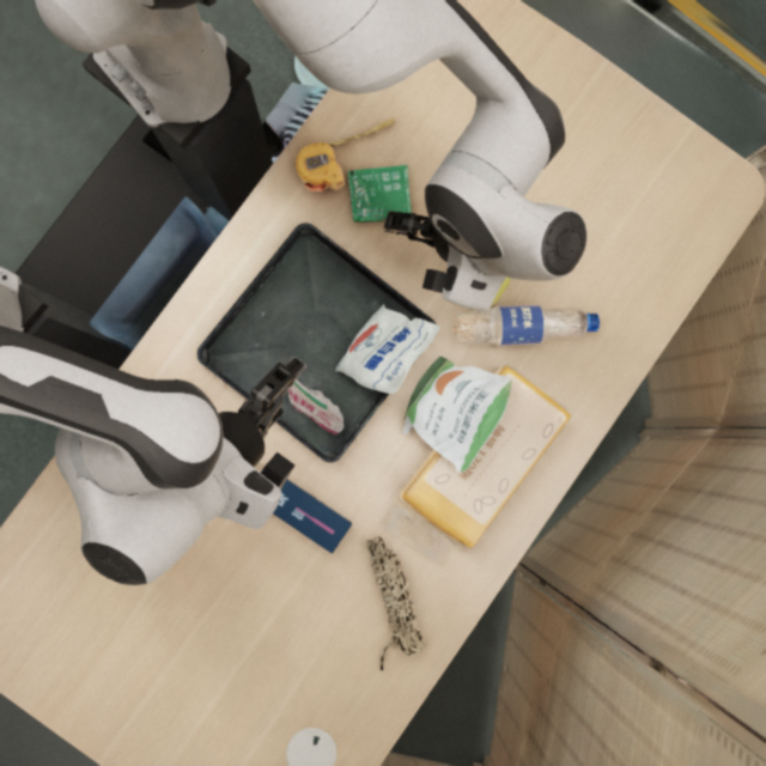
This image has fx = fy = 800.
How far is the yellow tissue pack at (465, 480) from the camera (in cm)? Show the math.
True size ≈ 31.4 cm
Opposite edges: (415, 547), (537, 385)
Size in the image = √((537 - 415)² + (547 - 385)²) = 203 px
Distance from the camera = focal length × true size / size in the image = 800 × 31.4 / 203 = 123.7 cm
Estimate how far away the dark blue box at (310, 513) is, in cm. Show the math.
True size ≈ 5.7 cm
Opposite edges: (299, 531), (320, 500)
Size in the image = √((320 - 299)² + (531 - 500)²) = 37 px
Distance from the camera = focal length × true size / size in the image = 800 × 5.7 / 37 = 123.2 cm
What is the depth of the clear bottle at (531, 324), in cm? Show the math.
True size ≈ 20.9 cm
Opposite edges: (452, 328), (587, 322)
Size in the image = √((587 - 452)² + (328 - 322)²) = 135 px
Distance from the camera = focal length × true size / size in the image = 800 × 20.9 / 135 = 123.9 cm
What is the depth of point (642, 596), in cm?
132.3
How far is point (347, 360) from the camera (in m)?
1.220
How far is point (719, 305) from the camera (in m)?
1.613
